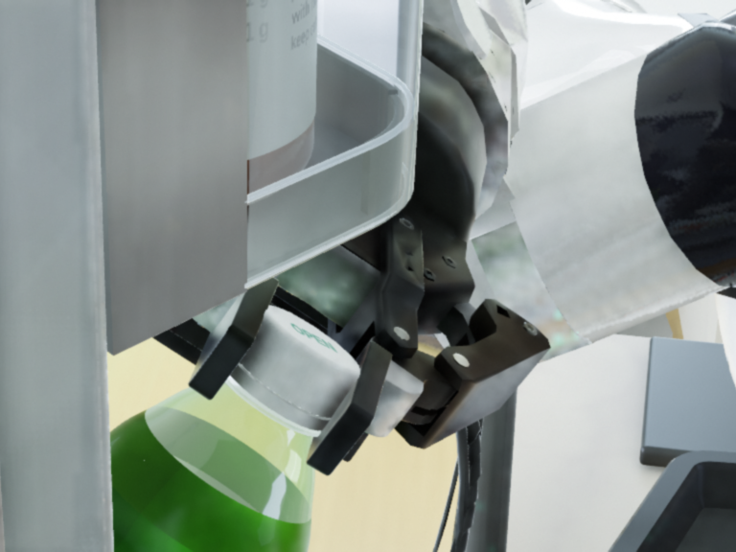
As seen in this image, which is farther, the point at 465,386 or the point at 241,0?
the point at 465,386

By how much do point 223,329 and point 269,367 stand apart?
0.01 metres

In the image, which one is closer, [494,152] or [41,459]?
[41,459]

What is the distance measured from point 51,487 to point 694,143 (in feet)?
1.26

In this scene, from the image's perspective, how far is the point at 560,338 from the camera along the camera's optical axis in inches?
28.40

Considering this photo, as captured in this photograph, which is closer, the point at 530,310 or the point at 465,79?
the point at 465,79

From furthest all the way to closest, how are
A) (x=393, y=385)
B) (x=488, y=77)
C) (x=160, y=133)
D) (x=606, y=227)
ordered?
(x=606, y=227)
(x=488, y=77)
(x=393, y=385)
(x=160, y=133)

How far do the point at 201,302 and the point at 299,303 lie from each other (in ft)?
0.96

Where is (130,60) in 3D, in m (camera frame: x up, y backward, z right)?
(0.037, -0.323, -0.041)

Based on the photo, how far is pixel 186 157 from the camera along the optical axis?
340 millimetres

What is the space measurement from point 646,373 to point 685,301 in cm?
126.1

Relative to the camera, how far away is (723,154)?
2.198ft

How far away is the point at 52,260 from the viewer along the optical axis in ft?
1.06

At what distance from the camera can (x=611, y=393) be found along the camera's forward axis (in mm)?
1923

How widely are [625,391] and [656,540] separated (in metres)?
0.58

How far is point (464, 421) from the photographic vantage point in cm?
53.8

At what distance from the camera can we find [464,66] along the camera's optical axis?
621mm

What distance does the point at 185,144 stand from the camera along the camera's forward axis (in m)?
0.34

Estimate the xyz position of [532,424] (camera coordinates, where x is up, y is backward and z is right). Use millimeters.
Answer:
(-146, -1862, 162)

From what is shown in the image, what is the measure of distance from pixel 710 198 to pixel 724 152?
17 mm

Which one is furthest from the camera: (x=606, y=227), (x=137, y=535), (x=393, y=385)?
(x=606, y=227)

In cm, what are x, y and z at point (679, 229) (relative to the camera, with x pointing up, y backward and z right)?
(1.7, -68.3, 11.3)

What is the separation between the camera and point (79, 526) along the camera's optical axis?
0.35m
